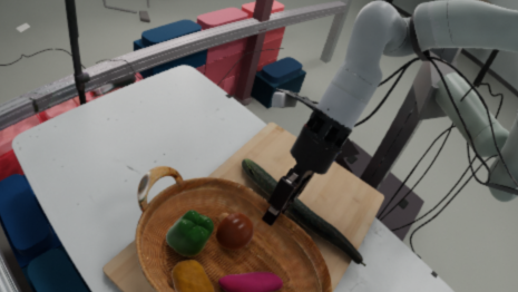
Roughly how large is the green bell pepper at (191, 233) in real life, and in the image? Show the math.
True size ≈ 6.4 cm
Endpoints: (176, 220), (204, 245)
Size in the image = √((204 - 176)² + (245 - 220)²) = 38 px
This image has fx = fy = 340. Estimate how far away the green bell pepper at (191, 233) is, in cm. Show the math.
Depth = focal length × true size / size in the image = 340 × 6.4 / 38 = 57.3 cm
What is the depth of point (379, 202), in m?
0.746
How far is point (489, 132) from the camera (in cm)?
55.7
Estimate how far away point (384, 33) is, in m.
0.424
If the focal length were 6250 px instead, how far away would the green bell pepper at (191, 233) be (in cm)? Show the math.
Depth = focal length × true size / size in the image = 6250 × 6.4 / 38 = 1052.6 cm
